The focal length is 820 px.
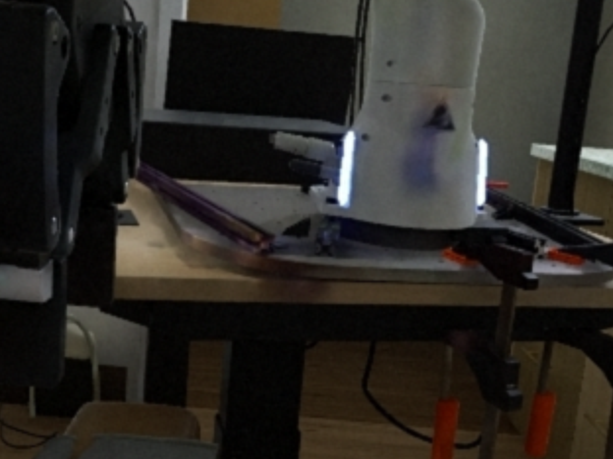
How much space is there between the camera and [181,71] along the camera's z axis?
1495 millimetres

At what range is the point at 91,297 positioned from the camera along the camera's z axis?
0.962ft

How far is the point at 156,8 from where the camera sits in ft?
6.833

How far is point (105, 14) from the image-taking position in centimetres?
24.4

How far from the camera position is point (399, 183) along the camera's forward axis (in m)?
0.830

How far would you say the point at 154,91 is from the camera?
6.964 ft

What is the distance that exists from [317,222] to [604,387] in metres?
1.241

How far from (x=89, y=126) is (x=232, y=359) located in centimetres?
58.9

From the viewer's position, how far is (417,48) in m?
0.810

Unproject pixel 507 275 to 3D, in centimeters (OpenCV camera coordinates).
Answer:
(17.8, 4.2, 75.6)

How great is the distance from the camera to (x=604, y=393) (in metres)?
1.926

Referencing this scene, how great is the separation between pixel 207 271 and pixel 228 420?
0.540 feet

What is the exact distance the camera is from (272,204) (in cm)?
103.3

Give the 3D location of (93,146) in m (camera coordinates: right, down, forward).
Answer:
(-0.058, -0.023, 0.217)

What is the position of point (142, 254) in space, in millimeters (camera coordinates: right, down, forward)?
(-159, 24, 772)
